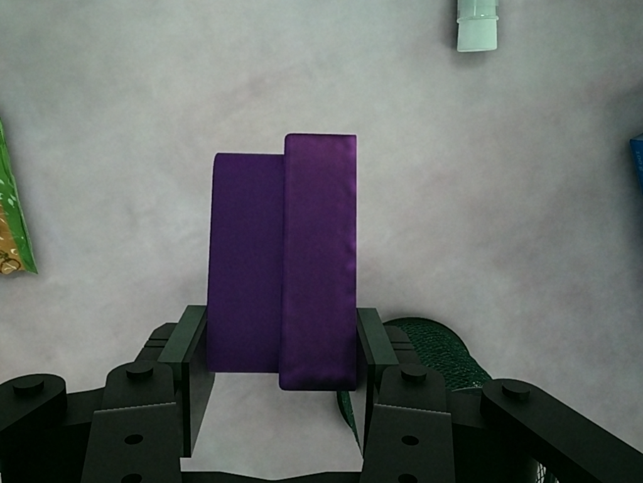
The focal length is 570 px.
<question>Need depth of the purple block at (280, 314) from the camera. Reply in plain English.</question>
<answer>Around 140 millimeters.</answer>
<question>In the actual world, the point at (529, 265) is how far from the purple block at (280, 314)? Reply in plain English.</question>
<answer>Roughly 243 millimeters in a straight line.</answer>
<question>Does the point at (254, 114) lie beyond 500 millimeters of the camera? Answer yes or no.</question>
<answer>no</answer>
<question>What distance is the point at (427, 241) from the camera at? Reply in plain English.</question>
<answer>Looks like 328 millimeters.</answer>
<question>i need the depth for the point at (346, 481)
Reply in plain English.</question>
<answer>Looks like 83 millimeters.</answer>
